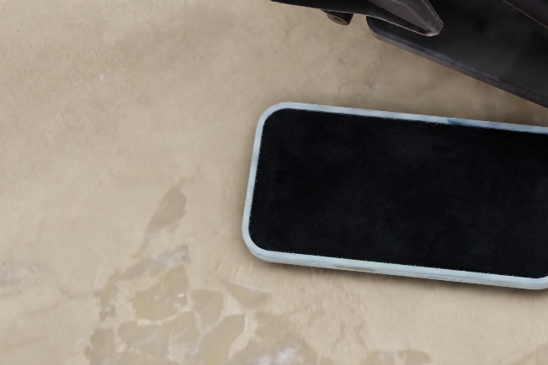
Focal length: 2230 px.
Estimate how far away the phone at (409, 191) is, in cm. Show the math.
Actual size ≈ 7.7 cm
Endpoints: (401, 275), (417, 114)
Size in pixels = √((417 - 401)² + (275 - 114)²) = 162 px
Distance from the camera = focal length · actual size / size in pixels = 2230 · 7.7 / 162 = 106.0 cm
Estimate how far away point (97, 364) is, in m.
1.026
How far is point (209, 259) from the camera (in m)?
1.039
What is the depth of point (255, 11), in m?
1.077
